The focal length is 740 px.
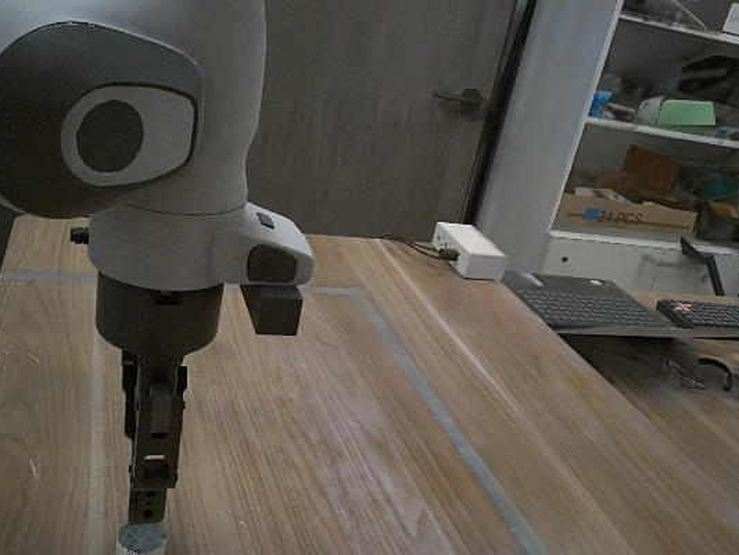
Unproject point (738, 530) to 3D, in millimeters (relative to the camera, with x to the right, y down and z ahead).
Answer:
(360, 247, 721)

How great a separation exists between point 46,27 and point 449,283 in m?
0.91

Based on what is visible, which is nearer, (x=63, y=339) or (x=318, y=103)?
(x=63, y=339)

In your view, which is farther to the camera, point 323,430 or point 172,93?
point 323,430

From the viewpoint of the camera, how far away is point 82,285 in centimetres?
92.0

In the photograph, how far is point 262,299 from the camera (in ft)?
1.42

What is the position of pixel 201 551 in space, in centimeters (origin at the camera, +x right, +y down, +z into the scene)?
(-12.8, 20.9, 56.5)

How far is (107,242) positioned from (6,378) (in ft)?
1.28

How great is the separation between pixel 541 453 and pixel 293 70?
1.76 m

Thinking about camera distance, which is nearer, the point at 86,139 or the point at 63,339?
the point at 86,139

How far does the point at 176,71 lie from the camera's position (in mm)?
341

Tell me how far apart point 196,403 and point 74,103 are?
48.4cm

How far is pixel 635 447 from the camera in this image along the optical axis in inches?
32.45

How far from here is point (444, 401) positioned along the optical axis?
0.83 meters

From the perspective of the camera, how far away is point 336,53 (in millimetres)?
2301

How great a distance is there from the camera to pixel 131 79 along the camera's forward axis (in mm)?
314

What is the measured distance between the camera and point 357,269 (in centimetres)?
113.9
